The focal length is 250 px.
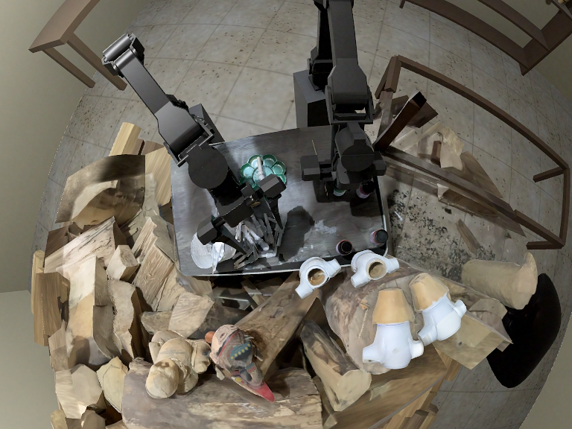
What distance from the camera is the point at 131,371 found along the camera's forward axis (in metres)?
0.408

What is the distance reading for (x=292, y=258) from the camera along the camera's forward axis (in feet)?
2.006

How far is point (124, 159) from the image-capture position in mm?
753

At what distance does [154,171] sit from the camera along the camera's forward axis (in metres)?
0.948

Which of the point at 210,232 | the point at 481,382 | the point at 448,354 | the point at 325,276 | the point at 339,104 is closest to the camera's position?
the point at 339,104

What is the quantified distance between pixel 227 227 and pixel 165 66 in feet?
5.597

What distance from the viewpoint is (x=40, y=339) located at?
2.233ft

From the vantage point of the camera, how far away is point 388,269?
1.595ft

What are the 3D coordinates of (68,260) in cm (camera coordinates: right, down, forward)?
(-85.3, 18.0, 70.0)

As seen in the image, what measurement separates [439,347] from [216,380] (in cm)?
66.2

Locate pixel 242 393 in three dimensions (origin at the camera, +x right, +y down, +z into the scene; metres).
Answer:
(-0.093, 0.382, 0.427)

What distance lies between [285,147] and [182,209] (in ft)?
1.112

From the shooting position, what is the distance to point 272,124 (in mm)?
1435

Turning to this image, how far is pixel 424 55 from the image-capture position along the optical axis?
1.446 meters

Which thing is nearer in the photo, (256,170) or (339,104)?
(339,104)

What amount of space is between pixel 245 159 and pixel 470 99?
1282 millimetres

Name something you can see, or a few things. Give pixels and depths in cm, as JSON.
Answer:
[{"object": "split wood log", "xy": [87, 192], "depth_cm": 61.8}]

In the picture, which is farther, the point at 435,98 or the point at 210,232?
the point at 435,98
